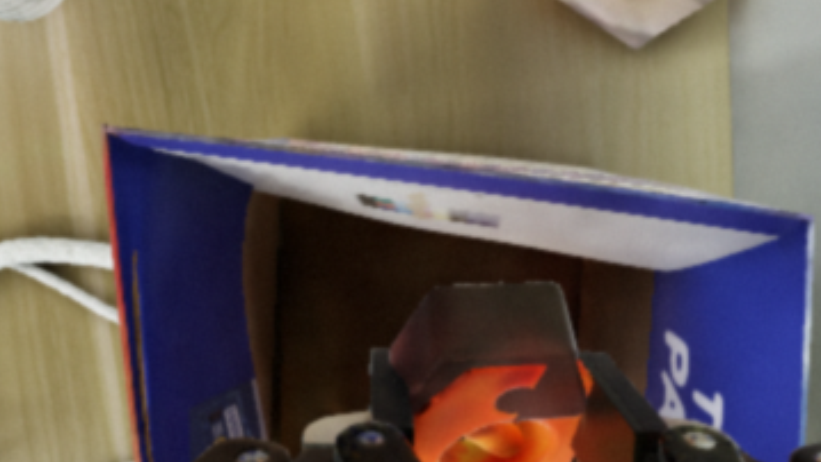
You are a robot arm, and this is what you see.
Distance from the jaw tips to the thick white rope @ (x=30, y=252) along the approach axis (cm)?

Around 22.8 cm to go.

For alignment with the thick white rope @ (x=30, y=252), what lateral step should the arm take (cm)?

19.9 cm left, approximately.

